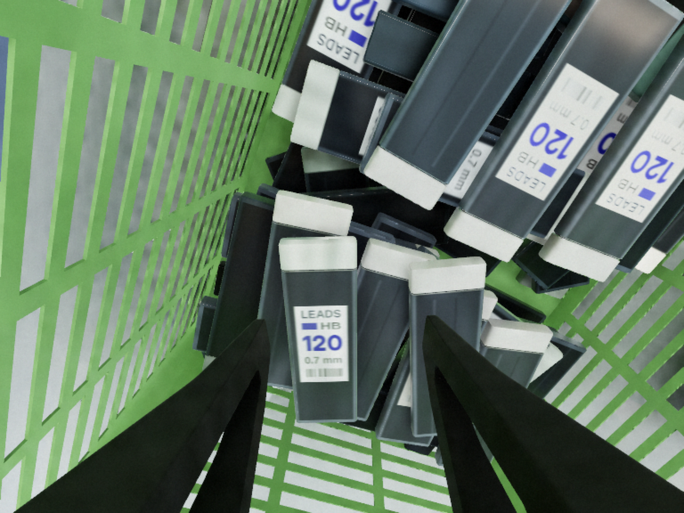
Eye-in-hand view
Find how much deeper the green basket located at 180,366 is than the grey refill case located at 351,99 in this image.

About 7.7cm

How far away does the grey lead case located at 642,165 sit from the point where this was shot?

About 14.1cm

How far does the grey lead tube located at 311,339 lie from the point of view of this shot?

About 16.5cm

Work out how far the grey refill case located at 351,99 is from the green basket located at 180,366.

About 18.3cm

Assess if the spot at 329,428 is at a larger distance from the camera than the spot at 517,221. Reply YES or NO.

YES

